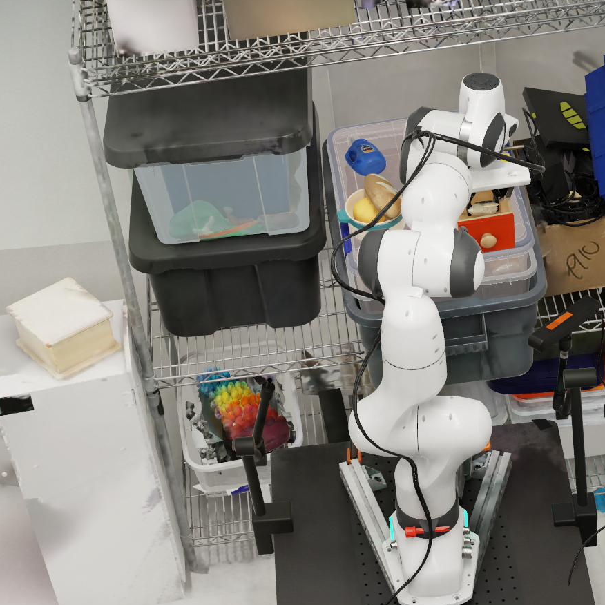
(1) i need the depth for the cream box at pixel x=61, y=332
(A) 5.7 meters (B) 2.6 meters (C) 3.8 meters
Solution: C
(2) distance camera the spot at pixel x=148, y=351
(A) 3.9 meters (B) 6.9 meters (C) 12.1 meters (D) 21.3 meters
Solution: A
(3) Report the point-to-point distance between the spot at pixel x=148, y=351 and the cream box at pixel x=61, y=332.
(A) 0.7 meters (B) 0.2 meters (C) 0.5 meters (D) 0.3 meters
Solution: B
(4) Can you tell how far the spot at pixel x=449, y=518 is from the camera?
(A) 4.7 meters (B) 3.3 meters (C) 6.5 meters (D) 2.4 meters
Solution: B
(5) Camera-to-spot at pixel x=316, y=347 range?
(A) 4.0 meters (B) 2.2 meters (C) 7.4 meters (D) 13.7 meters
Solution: A
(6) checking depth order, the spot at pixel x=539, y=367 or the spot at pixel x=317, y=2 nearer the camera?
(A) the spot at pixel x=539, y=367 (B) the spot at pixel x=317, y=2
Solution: B
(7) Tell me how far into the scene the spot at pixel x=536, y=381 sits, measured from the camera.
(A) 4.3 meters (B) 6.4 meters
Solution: A
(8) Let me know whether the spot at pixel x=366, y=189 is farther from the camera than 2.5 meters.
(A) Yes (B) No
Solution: A
